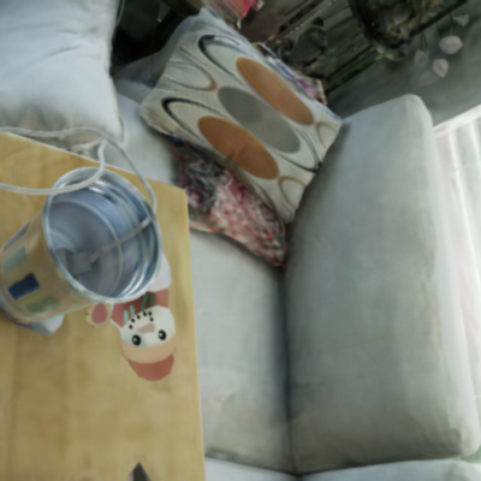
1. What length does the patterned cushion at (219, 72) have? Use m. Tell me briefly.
Maybe 0.45 m.
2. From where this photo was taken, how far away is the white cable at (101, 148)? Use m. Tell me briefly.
Its depth is about 0.47 m.
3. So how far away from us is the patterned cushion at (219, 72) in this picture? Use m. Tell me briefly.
1.41 m, roughly.
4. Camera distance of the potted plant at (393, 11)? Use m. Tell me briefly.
Looks like 1.51 m.
